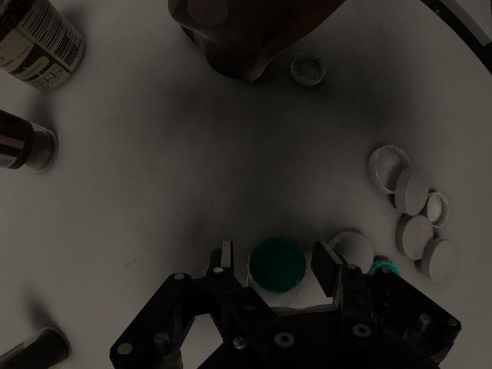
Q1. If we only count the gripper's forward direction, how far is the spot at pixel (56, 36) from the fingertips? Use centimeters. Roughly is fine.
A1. About 2cm, forward only.

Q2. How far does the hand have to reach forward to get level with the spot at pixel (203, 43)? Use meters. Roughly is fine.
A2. 0.04m along the approach axis.

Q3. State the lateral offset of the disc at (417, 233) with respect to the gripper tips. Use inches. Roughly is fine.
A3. Probably 5in to the right.

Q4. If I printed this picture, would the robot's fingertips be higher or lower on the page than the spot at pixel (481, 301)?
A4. In the picture, the robot's fingertips appear higher than the spot at pixel (481, 301).

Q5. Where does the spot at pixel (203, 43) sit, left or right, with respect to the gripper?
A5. From what I can see, left.

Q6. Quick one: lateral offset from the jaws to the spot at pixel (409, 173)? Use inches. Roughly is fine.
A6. 4in to the right, more or less.

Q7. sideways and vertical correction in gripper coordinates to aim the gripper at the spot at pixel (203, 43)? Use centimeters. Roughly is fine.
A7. You'd move 5cm to the left and 15cm up.

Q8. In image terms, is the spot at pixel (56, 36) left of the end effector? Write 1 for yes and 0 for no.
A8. 1

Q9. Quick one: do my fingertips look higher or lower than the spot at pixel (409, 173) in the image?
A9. In the image, the fingertips appear lower than the spot at pixel (409, 173).

